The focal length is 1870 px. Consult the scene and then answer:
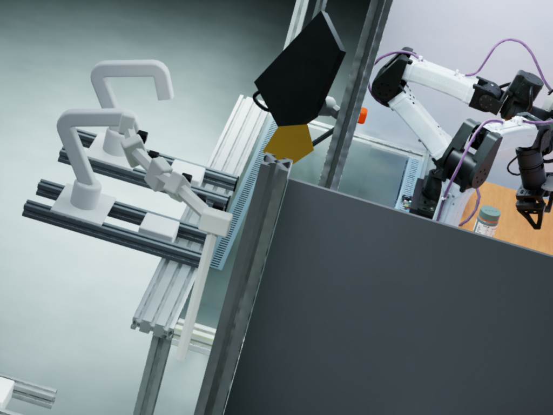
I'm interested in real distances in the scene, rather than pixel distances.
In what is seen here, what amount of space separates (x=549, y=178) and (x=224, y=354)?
71.12 inches

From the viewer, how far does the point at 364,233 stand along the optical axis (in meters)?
2.578

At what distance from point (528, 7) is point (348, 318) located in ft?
7.727

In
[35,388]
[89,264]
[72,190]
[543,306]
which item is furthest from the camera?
[89,264]

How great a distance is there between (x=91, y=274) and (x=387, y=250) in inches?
120.44

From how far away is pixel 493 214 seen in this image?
4.514 m

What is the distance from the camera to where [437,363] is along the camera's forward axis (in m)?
2.648

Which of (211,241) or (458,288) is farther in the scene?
(211,241)

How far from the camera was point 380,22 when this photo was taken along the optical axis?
353.2 cm

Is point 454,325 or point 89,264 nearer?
point 454,325

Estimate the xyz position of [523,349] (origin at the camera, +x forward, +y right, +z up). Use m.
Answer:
(2.615, 0.345, -0.198)

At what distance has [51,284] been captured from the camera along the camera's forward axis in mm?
5454

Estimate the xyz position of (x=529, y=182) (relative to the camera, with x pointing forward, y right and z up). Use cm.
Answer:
(428.9, 57.9, 5.6)

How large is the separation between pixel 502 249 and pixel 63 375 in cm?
269.3

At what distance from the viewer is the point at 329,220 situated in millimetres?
2579

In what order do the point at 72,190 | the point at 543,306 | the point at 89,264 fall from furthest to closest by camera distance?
the point at 89,264
the point at 72,190
the point at 543,306

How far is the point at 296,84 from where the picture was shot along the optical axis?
3721 mm

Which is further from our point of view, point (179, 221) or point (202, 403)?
point (179, 221)

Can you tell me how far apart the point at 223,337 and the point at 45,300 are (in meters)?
2.793

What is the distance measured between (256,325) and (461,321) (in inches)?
11.51

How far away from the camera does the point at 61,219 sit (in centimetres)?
420.4

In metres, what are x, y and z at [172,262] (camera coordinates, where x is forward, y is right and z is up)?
(4.199, -0.234, -0.123)

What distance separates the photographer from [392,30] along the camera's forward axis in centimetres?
492.6
